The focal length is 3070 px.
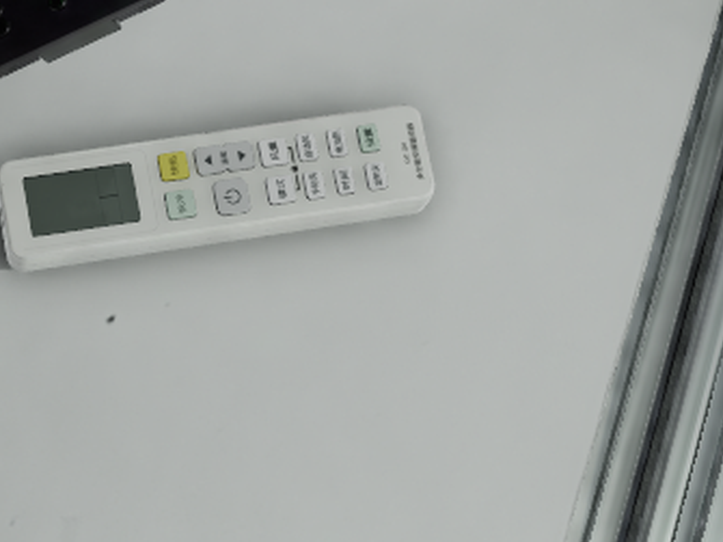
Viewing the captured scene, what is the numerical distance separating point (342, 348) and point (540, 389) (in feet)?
0.234

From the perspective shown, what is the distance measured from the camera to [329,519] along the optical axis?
1053 mm

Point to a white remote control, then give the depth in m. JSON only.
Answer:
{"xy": [346, 158], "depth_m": 1.067}

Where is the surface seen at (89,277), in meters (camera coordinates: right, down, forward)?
(-0.094, 0.002, 1.062)

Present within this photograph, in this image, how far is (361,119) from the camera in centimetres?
107.1

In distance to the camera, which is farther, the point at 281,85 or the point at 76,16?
the point at 281,85

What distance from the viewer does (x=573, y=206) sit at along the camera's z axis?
1096mm

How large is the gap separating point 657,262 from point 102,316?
0.208 m

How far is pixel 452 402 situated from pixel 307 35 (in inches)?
5.60

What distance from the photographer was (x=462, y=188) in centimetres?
109.2

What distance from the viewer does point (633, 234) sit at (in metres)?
1.097

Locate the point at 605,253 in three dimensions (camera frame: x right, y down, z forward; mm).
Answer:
(87, -6, 1094)

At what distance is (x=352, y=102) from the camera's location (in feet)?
3.588

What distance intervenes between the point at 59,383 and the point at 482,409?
0.148 m

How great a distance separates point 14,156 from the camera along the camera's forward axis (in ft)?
3.508

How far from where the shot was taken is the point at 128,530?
104.2 centimetres

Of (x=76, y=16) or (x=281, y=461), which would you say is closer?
(x=76, y=16)
